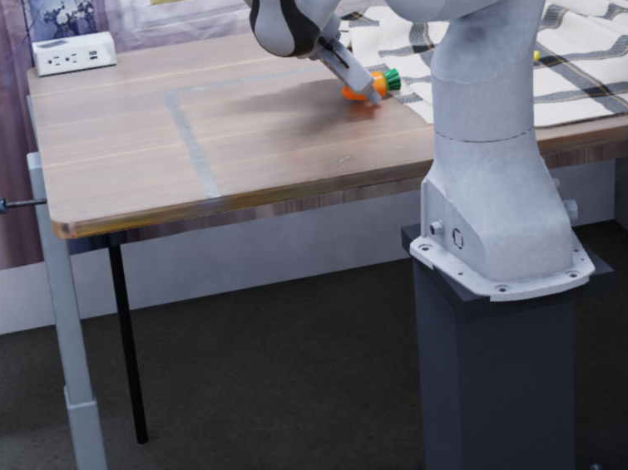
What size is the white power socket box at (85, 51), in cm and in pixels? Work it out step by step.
Real size ≈ 14.0 cm
Endpoints: (35, 60), (114, 47)
Size in pixels = √((114 − 35)² + (60 − 47)²) = 80 px
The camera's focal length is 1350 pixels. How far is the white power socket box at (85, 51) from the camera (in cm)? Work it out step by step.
Distance from the camera = focal length × real size / size in pixels = 1350 × 14.0 / 80 = 236.2 cm
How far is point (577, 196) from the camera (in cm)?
356.4
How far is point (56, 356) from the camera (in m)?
3.206
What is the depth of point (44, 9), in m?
2.409
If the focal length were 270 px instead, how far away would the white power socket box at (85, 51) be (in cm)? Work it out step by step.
Distance from the camera = focal length × real size / size in pixels = 270 × 14.0 / 80 = 47.2 cm
